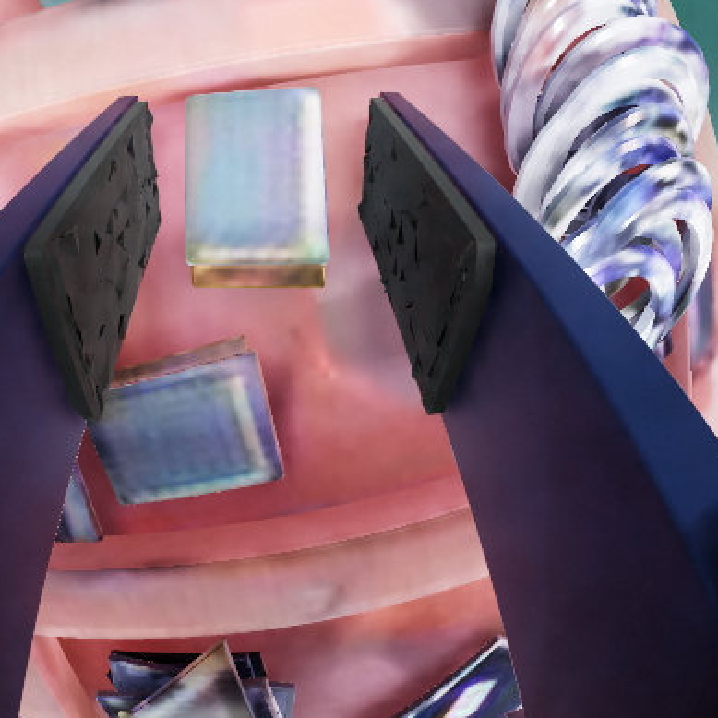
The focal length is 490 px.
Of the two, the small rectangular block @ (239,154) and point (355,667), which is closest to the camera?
the small rectangular block @ (239,154)

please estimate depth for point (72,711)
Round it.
4 inches

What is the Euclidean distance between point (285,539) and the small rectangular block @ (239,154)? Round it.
3 inches

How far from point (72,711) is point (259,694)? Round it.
2 inches

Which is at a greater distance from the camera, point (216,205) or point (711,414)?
point (711,414)

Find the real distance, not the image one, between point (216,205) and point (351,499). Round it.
3 inches

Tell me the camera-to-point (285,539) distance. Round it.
4 inches

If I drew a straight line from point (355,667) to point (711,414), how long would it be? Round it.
4 inches

